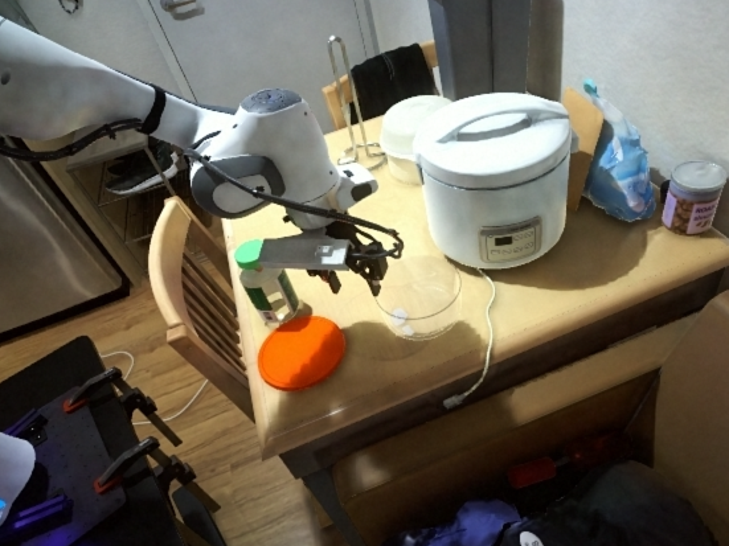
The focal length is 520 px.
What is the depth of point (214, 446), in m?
1.71
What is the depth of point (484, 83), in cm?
127.4
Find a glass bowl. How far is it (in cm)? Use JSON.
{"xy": [410, 287], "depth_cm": 96.9}
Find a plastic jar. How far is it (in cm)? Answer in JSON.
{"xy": [686, 213], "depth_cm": 91.9}
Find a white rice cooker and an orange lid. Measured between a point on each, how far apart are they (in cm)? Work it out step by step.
White rice cooker: pixel (478, 205), depth ≈ 84.7 cm
Orange lid: pixel (322, 352), depth ≈ 89.5 cm
Difference in the image plane ≈ 36.2 cm
Depth difference = 89.5 - 84.7 = 4.8 cm
Total distance = sqrt(difference in the image plane^2 + depth difference^2) = sqrt(36.2^2 + 4.8^2) = 36.5 cm
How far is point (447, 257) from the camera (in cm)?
102.3
